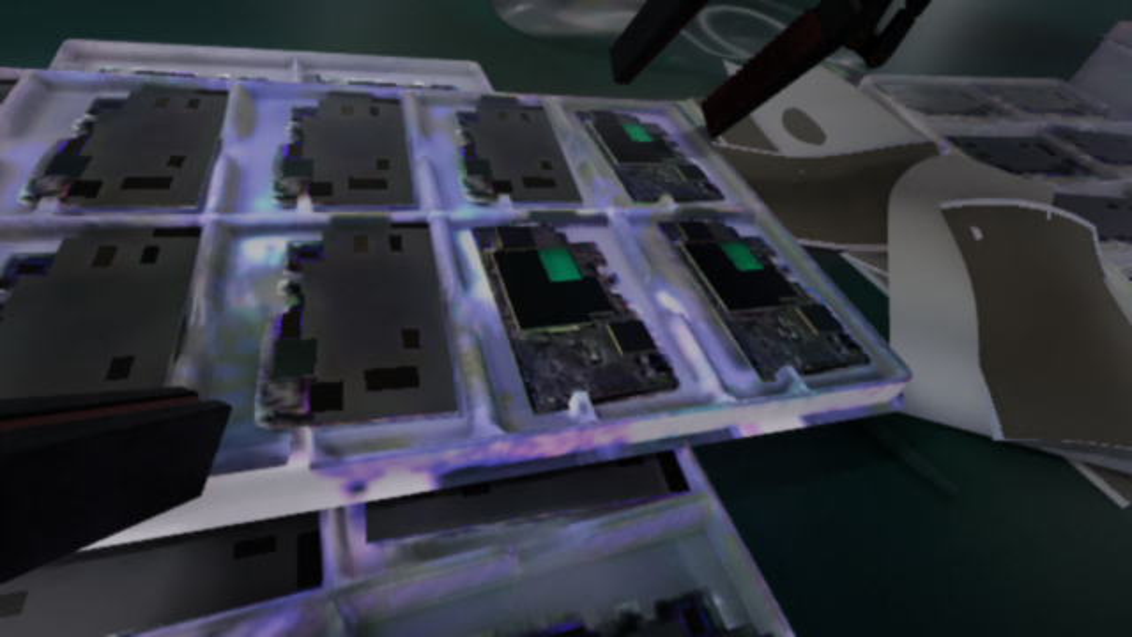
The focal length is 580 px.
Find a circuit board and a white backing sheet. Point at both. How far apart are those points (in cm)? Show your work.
Circuit board: at (506, 149), depth ≈ 28.3 cm
White backing sheet: at (925, 269), depth ≈ 31.2 cm
Offset across the image ≈ 23.1 cm
Depth offset = 31.2 − 28.3 = 2.9 cm
Straight-line distance = √(offset across the image² + depth offset²) = √(23.1² + 2.9²) = 23.3 cm
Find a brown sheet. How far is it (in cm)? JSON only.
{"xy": [1060, 328], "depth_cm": 28.0}
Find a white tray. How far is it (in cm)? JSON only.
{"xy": [374, 583], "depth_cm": 14.0}
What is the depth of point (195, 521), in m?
0.14
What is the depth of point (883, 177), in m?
0.37
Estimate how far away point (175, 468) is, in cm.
12.2
